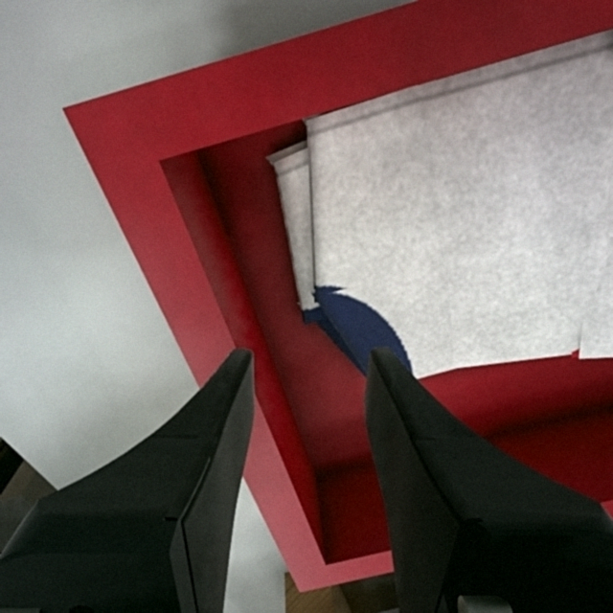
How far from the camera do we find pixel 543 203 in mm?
192

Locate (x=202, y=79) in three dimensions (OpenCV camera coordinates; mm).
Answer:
(-32, -69, 128)

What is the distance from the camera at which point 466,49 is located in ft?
0.424

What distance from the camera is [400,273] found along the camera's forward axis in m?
0.213

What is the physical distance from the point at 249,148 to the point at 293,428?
0.547 feet

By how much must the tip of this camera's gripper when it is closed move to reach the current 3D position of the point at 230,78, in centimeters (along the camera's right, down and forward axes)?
(-2.5, -9.0, 0.4)

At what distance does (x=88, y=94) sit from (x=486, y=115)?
17.4 centimetres

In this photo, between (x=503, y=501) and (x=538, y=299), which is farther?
(x=538, y=299)

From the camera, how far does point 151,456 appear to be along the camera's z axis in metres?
0.072

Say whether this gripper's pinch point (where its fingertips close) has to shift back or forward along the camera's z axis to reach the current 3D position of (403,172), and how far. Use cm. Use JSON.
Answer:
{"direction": "forward", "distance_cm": 6.6}

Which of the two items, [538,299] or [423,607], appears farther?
[538,299]

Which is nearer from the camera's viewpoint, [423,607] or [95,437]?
[423,607]

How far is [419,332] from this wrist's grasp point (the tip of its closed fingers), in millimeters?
129

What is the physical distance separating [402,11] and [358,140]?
62 mm

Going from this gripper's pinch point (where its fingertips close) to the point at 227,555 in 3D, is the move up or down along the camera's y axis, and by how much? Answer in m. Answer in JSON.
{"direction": "down", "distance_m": 0.034}

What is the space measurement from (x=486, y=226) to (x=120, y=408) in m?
0.241

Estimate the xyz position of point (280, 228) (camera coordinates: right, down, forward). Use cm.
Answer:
(-1.4, -4.1, 21.7)

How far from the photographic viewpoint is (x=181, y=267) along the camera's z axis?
15.6 centimetres

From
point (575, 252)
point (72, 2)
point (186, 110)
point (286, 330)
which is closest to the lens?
point (186, 110)

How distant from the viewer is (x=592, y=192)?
0.187m

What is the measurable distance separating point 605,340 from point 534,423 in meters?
0.096

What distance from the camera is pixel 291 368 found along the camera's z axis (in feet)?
0.850

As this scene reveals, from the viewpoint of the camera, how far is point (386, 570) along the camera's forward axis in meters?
0.256

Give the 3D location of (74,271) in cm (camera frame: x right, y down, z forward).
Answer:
(-12.5, -1.9, 22.5)

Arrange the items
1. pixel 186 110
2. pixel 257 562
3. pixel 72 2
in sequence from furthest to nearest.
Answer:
pixel 257 562, pixel 72 2, pixel 186 110

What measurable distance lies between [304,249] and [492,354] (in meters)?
0.130

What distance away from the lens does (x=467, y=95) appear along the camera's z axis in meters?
0.174
